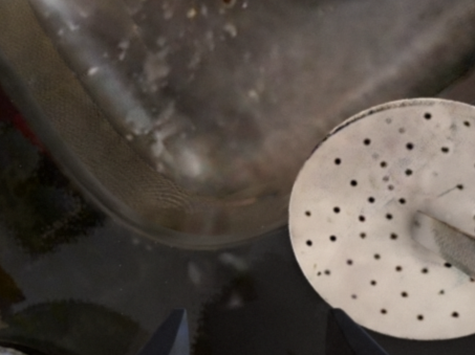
> Quick one: lateral offset from the jaws to the perforated steamer disc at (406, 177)? Answer in centimetres. A rough figure will do.
Close to 7 cm right.
> In which lateral direction, left or right, does point (319, 278) sit relative to the gripper?
Right, that's it.
> How far must I translate sideways so my jaws align with point (474, 239)? Answer in centimetres. A rough figure will do.
Around 8 cm right.
> How far forward is the perforated steamer disc, measured from the fingertips along where the gripper points? Answer in centimetres. A rough figure will do.
Close to 11 cm.
